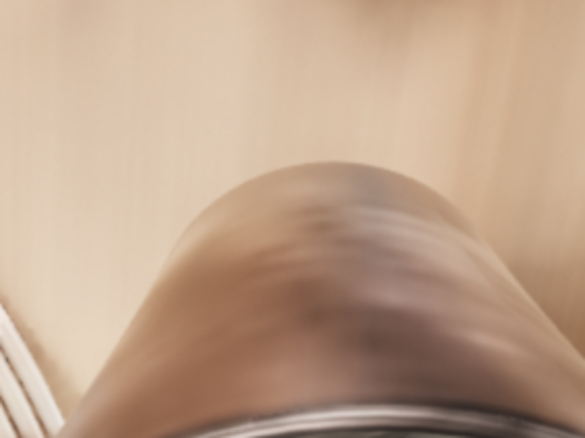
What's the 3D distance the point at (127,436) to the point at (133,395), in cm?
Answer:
About 1cm, straight-line.
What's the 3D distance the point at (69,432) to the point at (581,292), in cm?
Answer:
About 19cm, straight-line.
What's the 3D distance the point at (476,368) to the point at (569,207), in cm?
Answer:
About 18cm, straight-line.
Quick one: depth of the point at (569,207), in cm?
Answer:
I'd say 26cm.
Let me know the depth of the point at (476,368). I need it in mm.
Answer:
Close to 85mm.
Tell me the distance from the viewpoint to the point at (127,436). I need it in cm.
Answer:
Estimated at 8cm.
